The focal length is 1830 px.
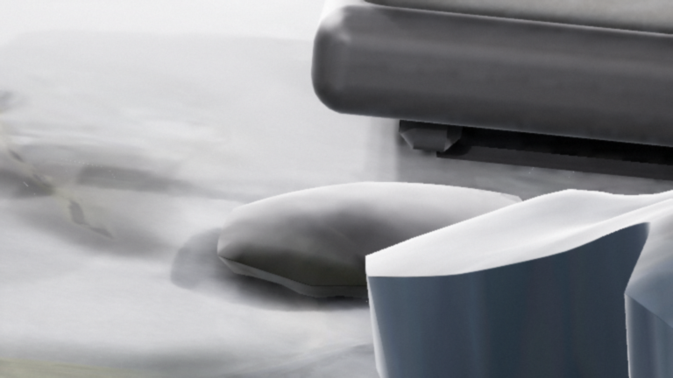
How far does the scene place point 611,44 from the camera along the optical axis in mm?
1115

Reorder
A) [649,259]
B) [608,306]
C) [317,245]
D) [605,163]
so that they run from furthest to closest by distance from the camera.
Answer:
[605,163]
[317,245]
[608,306]
[649,259]

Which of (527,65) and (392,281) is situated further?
(527,65)

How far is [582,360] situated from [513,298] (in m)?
0.034

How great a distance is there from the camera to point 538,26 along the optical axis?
112.3cm

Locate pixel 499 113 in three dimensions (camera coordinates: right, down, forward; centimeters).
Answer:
(10.0, -4.7, 112.2)

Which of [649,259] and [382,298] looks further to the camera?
[382,298]

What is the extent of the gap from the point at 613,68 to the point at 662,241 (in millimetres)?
569

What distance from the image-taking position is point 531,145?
1.221 metres

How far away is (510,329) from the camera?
64.3cm

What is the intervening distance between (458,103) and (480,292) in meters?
0.479

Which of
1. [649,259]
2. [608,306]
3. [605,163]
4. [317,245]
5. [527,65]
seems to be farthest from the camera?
[605,163]

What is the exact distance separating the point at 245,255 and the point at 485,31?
290 mm

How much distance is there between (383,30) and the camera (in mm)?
1114

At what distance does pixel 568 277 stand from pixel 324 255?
11.38 inches

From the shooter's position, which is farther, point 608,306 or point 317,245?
point 317,245

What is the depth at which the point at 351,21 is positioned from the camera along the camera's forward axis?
111.7 cm

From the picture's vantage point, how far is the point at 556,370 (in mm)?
634

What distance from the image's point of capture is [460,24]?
1119 mm

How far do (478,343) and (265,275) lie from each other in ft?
0.818

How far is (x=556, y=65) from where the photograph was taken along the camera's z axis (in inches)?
43.76

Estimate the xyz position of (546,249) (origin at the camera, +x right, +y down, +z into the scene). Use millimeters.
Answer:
(72, 21, 630)

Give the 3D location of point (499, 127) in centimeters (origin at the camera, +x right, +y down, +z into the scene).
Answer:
(10.1, -3.8, 113.4)
